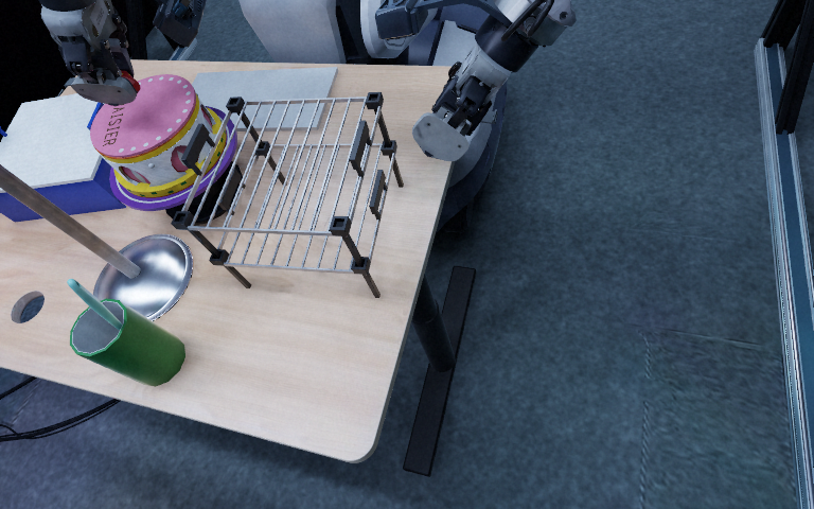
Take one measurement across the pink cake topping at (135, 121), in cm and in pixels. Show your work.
True span ~ 13.8 cm
Edges: (96, 149), (190, 84)
Span in pixels = sqrt((190 - 96)**2 + (149 - 84)**2) = 114 px
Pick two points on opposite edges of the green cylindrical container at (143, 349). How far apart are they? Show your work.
True span ~ 12.6 cm
Edges: (77, 317), (181, 368)
Span in pixels = sqrt((181 - 77)**2 + (368 - 317)**2) = 116 px
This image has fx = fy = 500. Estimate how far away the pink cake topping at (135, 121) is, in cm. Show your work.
Depth = focal length * true span / span in pixels = 500 * 13.8 / 114 = 60.5 cm
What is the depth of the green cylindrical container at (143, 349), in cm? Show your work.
Depth = focal length * true span / span in pixels = 500 * 12.6 / 116 = 54.3 cm
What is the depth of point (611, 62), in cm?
158.2
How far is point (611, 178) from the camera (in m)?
1.356
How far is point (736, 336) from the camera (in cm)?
108.5
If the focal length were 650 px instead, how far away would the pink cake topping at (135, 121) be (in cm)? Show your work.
Depth = focal length * true span / span in pixels = 650 * 13.8 / 114 = 78.7 cm
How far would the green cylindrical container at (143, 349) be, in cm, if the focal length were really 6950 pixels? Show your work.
Depth = focal length * true span / span in pixels = 6950 * 12.6 / 116 = 754.9 cm
